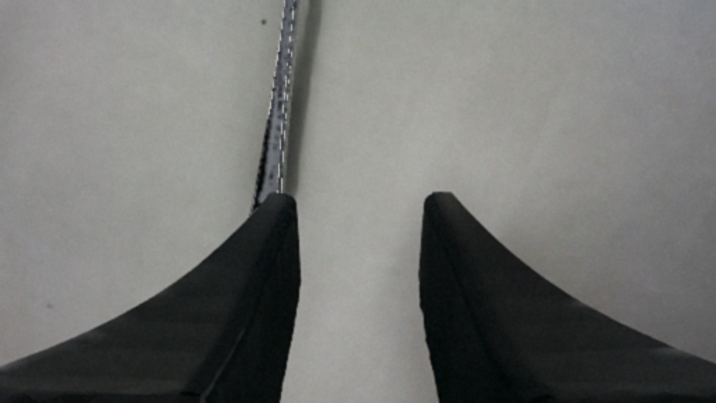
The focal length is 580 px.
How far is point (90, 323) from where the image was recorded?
0.694 feet

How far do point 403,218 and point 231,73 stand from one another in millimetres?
78

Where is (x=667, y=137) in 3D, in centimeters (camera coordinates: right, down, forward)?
(8.0, -1.6, 14.9)

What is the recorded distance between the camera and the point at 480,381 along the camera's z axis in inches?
2.59

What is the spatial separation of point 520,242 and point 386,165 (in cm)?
4.5

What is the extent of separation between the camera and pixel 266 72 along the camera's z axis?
19.1 cm

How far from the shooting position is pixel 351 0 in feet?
0.595

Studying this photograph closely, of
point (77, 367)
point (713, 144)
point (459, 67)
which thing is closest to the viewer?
point (77, 367)

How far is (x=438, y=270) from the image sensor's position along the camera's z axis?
0.097 m

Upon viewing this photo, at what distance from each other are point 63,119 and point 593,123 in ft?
0.616

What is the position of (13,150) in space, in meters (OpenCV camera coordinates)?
(-0.137, -0.020, 0.229)

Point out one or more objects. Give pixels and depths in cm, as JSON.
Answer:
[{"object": "silver metal fork", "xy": [276, 129], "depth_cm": 17.8}]

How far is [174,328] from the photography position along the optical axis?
0.065 meters

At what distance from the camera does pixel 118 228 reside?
20.9cm

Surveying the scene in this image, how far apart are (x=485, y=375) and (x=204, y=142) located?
15.6 cm

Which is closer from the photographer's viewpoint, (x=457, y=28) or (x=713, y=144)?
(x=713, y=144)

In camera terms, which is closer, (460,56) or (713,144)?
(713,144)

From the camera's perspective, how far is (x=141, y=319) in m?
0.068
